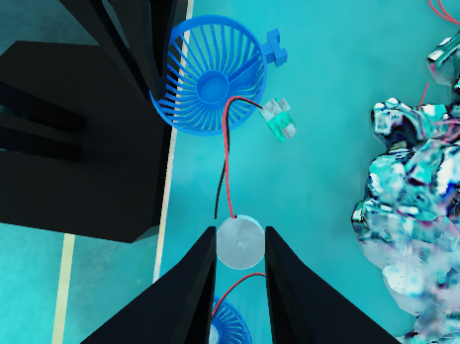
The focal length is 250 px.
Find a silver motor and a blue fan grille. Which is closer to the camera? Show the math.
Silver motor: pixel (233, 251), depth ≈ 11.1 cm
Blue fan grille: pixel (209, 99), depth ≈ 20.5 cm
Depths: 11.1 < 20.5
Closer to the camera: silver motor
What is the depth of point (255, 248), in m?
0.111
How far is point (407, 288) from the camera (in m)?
0.185
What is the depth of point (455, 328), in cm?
18.0
